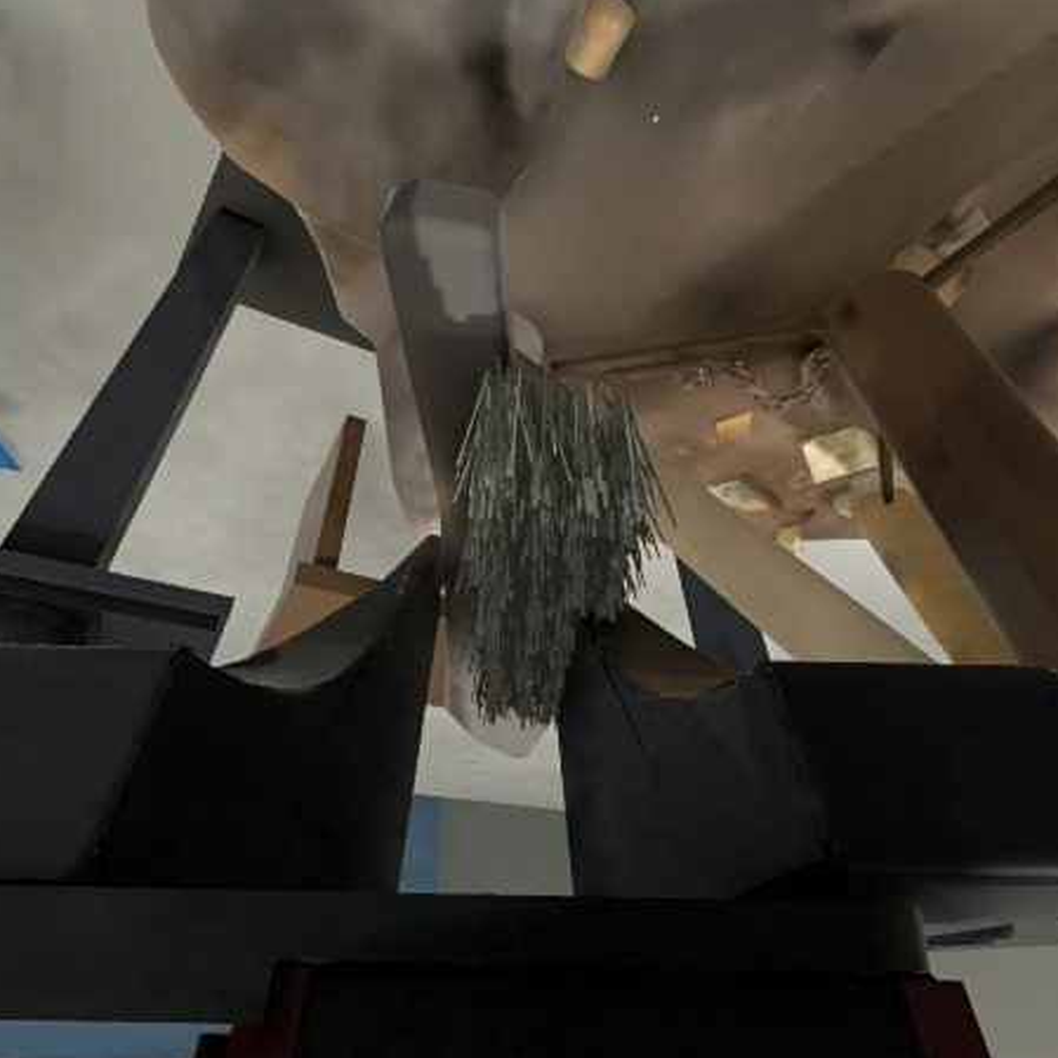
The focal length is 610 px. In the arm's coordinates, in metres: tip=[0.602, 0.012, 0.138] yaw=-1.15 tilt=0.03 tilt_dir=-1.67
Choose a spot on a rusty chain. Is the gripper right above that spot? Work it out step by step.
Rusty chain: pixel (750, 389)
Where the gripper would land: (494, 256)
Error right in the picture ≈ 0.110 m
Error up in the picture ≈ -0.057 m
Picture right, in the arm's axes = (cos(yaw), sin(yaw)) = (cos(-1.15), sin(-1.15)) = (0.408, -0.913)
Picture up, in the arm's axes = (-sin(yaw), cos(yaw)) = (0.913, 0.408)
Move = error right × picture right + error up × picture up = 0.110 × (0.408, -0.913) + (-0.057) × (0.913, 0.408) = (-0.007, -0.124) m
Goal = tip + move = (0.602, 0.012) + (-0.007, -0.124) = (0.595, -0.112) m
Length of the move = √((-0.007)² + (-0.124)²) = 0.124 m
Lined up (within 0.02 m)? 0.124 ≥ 0.02, so no
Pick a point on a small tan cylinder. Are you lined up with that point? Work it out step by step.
Small tan cylinder: pixel (609, 15)
Where the gripper would land: (494, 256)
Error right in the picture ≈ 0.030 m
Error up in the picture ≈ 0.079 m
Picture right, in the arm's axes = (cos(yaw), sin(yaw)) = (cos(-1.15), sin(-1.15)) = (0.408, -0.913)
Picture up, in the arm's axes = (-sin(yaw), cos(yaw)) = (0.913, 0.408)
Move = error right × picture right + error up × picture up = 0.030 × (0.408, -0.913) + 0.079 × (0.913, 0.408) = (0.084, 0.005) m
Goal = tip + move = (0.602, 0.012) + (0.084, 0.005) = (0.686, 0.017) m
Length of the move = √(0.084² + 0.005²) = 0.084 m
Lined up (within 0.02 m)? 0.084 ≥ 0.02, so no
